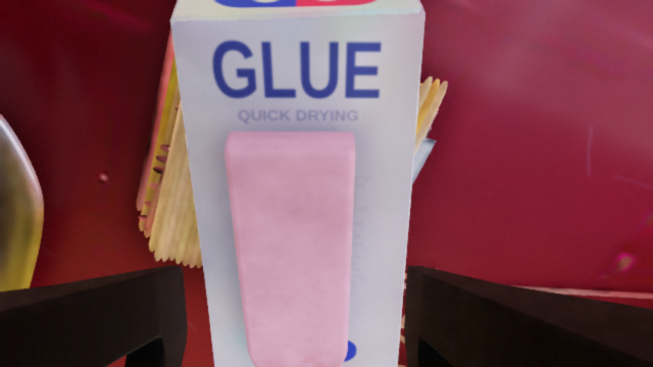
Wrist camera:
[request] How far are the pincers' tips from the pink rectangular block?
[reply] The pink rectangular block is 2.1cm away.
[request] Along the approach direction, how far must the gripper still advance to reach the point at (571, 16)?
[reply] 4.3cm in the pointing direction.
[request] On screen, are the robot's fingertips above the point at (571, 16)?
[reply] No.
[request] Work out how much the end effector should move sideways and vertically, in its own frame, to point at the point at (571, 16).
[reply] It's 6.0cm right and 4.7cm up.
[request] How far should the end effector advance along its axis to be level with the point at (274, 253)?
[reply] 1.6cm from the fingertips.
